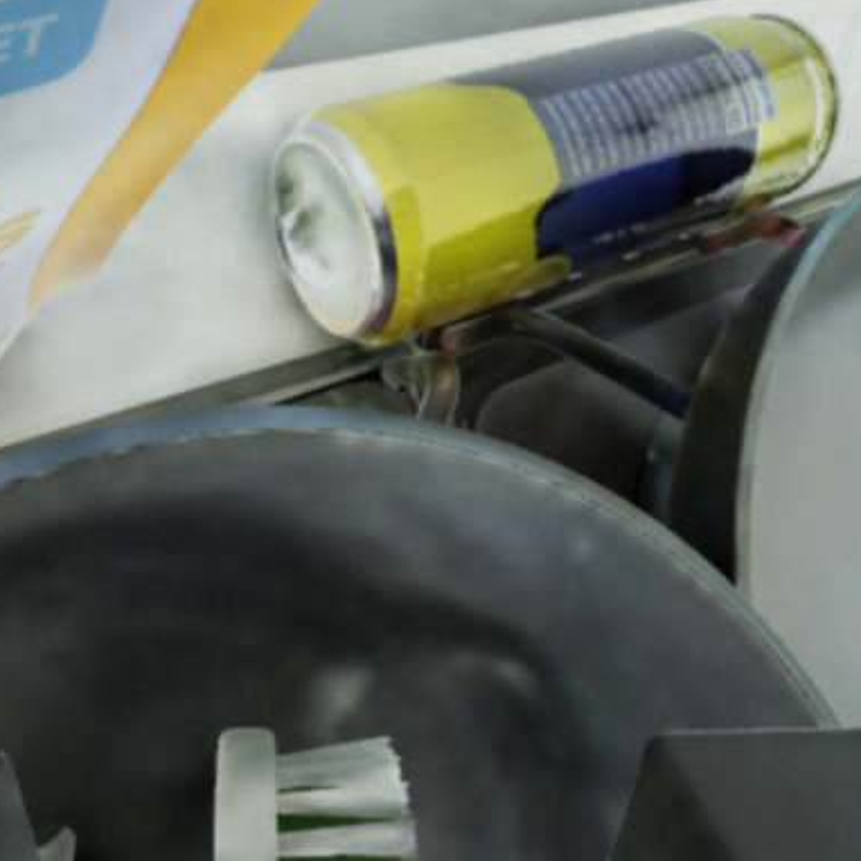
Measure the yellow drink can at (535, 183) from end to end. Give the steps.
True size: about 15.7 cm
Edges: (277, 242), (842, 114)
Size in pixels = sqrt((842 - 277)^2 + (242 - 114)^2) = 579 px
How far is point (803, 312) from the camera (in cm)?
22.4
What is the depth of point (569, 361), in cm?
28.6
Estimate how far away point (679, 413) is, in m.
0.226
